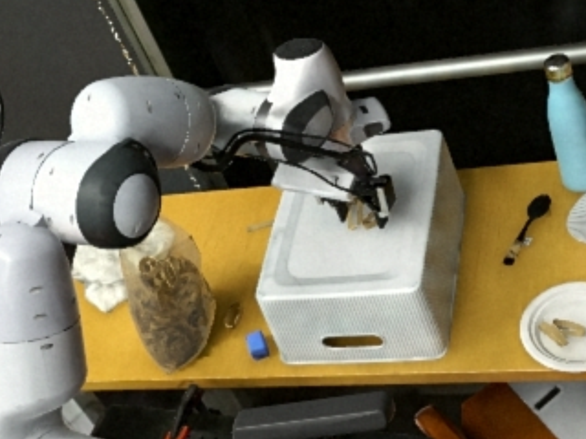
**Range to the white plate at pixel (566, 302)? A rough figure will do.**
1.7m.

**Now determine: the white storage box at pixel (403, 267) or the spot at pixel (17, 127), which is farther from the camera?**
The spot at pixel (17, 127).

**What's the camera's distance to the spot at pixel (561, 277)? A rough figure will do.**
1.7m.

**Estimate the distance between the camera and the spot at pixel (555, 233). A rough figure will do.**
1.8m.

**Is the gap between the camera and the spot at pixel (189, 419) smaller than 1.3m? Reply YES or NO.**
NO.

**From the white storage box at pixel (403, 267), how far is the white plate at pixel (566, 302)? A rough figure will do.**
0.3m.

